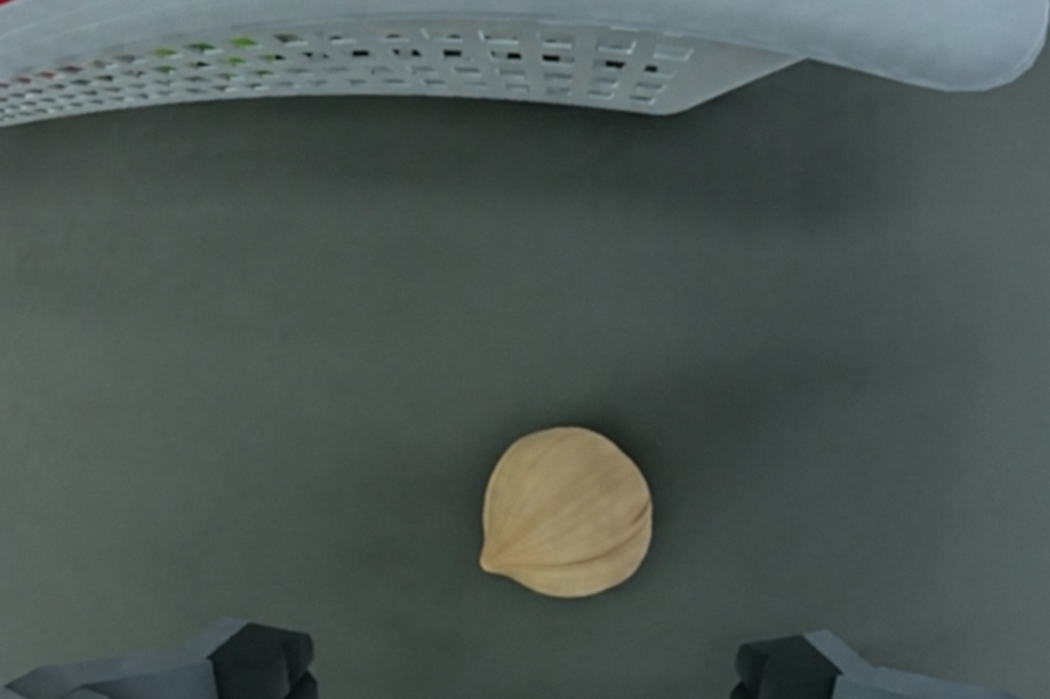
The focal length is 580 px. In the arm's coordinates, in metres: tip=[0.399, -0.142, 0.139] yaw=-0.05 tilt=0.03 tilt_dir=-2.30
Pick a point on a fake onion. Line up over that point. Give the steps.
Fake onion: at (584, 533)
Spot straight below the gripper: (530, 584)
Gap right in the image ≈ 0.011 m
Gap up in the image ≈ 0.016 m
Image right, in the arm's axes = (cos(yaw), sin(yaw)) = (cos(-0.05), sin(-0.05)) = (0.999, -0.050)
Image up, in the arm's axes = (-sin(yaw), cos(yaw)) = (0.050, 0.999)
Move = gap right × image right + gap up × image up = 0.011 × (0.999, -0.050) + 0.016 × (0.050, 0.999) = (0.012, 0.015) m
Target = tip + move = (0.399, -0.142) + (0.012, 0.015) = (0.411, -0.127) m
Distance to move = √(0.012² + 0.015²) = 0.019 m
Lined up before moving (within 0.02 m)? 0.019 < 0.02, so yes
